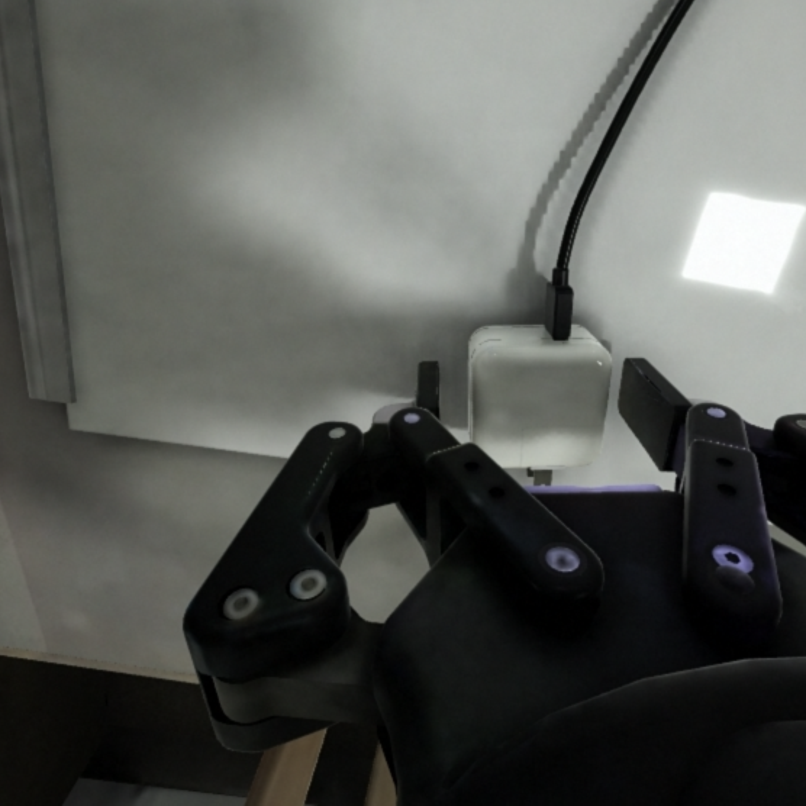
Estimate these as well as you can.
> The point at (x=73, y=561), relative to the gripper: left side or right side?
left
> The point at (x=109, y=279) — how much sideways and how much up or down to line up?
148 mm left, 35 mm up
> How far do the fingertips need to slide left or right to match up with the point at (x=0, y=361)?
207 mm left
